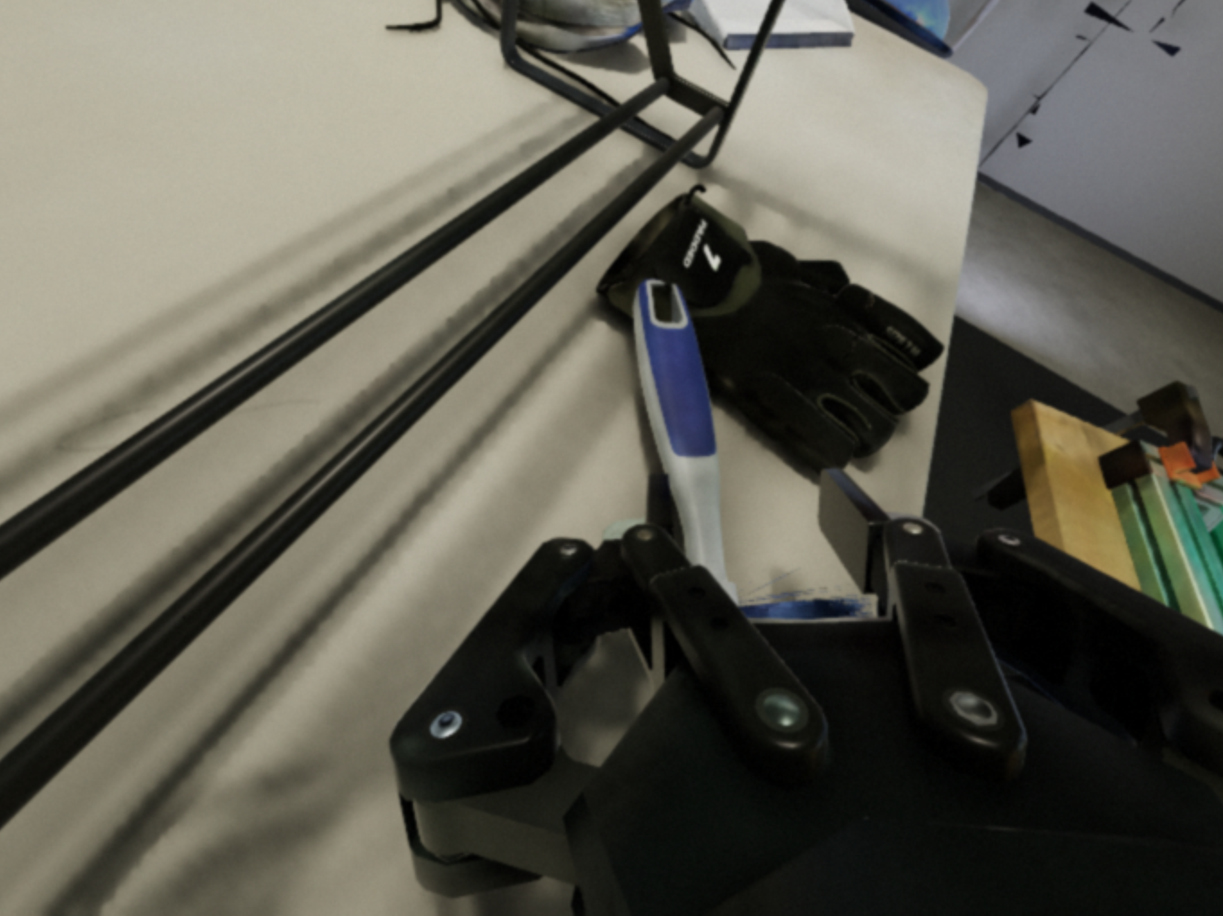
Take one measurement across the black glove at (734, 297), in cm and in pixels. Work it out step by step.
Actual span ≈ 17.0 cm
Endpoints: (642, 228), (899, 421)
Apparent span = √((899 − 642)² + (421 − 228)²) = 321 px
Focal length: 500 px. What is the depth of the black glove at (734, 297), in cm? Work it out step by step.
Distance = focal length × actual span / apparent span = 500 × 17.0 / 321 = 26.5 cm
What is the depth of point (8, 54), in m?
0.25
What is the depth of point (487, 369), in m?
0.22
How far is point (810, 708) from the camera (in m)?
0.07
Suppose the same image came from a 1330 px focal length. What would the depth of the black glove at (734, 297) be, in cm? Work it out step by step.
Distance = focal length × actual span / apparent span = 1330 × 17.0 / 321 = 70.4 cm
